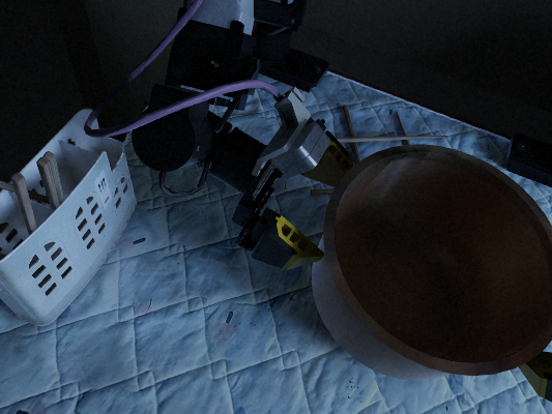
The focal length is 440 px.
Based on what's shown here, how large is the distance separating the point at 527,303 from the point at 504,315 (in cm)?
3.8

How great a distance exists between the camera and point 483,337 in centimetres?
49.1

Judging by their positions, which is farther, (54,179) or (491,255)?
(491,255)

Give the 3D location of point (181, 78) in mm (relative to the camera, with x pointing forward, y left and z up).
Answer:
(439, 95, 129)

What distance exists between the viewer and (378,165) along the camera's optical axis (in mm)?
461

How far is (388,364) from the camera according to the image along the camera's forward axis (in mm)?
426

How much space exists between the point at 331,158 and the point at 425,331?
0.230 m

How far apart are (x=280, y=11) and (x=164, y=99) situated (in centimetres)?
36.4

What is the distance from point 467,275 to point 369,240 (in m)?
0.122

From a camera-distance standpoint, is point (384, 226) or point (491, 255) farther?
point (384, 226)

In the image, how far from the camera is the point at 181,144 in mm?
370

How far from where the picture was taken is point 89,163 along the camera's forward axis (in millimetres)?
469

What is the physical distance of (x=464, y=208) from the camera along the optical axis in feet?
1.689

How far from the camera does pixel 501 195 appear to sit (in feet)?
1.529

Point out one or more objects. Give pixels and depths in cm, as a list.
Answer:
- brown pot [433,247]: 56.1 cm

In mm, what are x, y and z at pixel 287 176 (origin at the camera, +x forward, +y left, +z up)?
(402, -10, 28)

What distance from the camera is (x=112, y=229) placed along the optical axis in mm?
527

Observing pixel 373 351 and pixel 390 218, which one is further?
pixel 390 218
